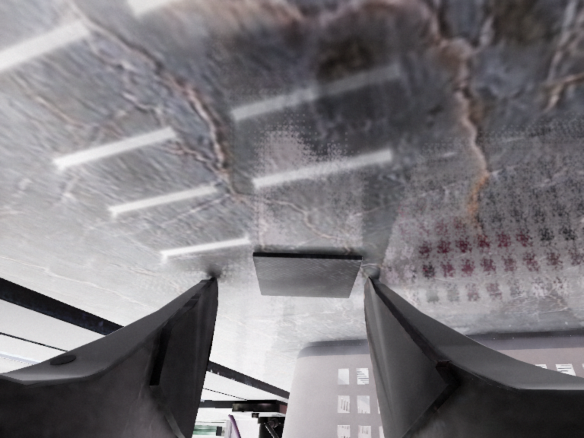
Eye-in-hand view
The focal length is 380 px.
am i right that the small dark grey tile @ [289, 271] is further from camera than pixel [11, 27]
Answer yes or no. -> yes
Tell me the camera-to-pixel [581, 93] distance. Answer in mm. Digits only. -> 67
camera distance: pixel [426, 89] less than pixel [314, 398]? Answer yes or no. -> yes
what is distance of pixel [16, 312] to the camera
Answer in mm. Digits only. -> 196
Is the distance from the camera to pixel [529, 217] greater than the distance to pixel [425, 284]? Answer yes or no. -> no
